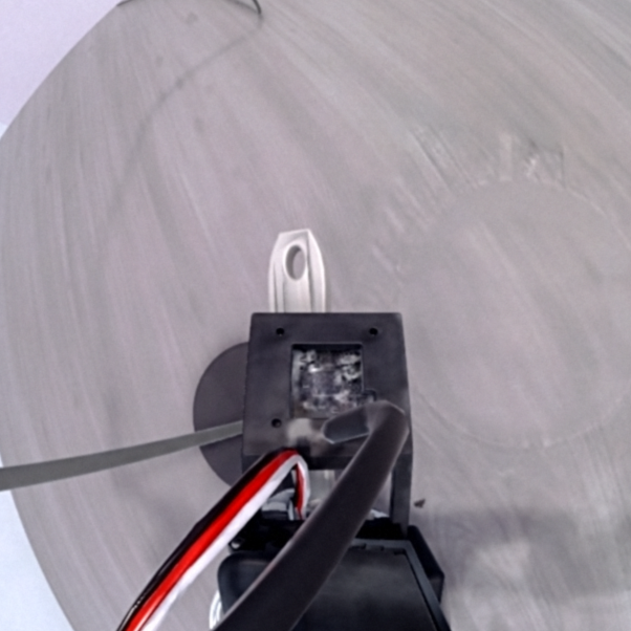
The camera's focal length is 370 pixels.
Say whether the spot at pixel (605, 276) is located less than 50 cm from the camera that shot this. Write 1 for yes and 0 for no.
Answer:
1
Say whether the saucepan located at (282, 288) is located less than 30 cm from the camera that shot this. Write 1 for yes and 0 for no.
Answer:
1
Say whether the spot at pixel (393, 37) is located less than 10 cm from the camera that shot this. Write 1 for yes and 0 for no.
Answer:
0
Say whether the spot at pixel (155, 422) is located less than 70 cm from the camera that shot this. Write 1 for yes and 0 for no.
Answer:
1
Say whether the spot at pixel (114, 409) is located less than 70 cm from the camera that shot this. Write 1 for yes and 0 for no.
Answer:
1
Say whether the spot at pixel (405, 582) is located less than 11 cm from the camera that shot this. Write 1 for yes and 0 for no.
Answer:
1
